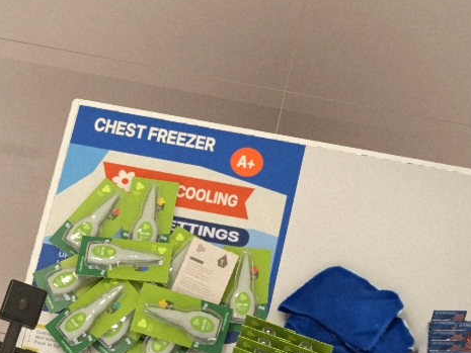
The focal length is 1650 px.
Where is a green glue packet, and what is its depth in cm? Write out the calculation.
Position in the image: (183, 320)
Endpoints: (136, 305), (226, 333)
Size in pixels = sqrt((226 - 136)^2 + (333 - 305)^2) = 94 px
Actual size ≈ 11.4 cm
Depth = focal length * actual size / size in pixels = 1650 * 11.4 / 94 = 200.1 cm
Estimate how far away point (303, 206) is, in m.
2.089
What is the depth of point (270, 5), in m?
3.228
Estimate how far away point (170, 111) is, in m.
3.116
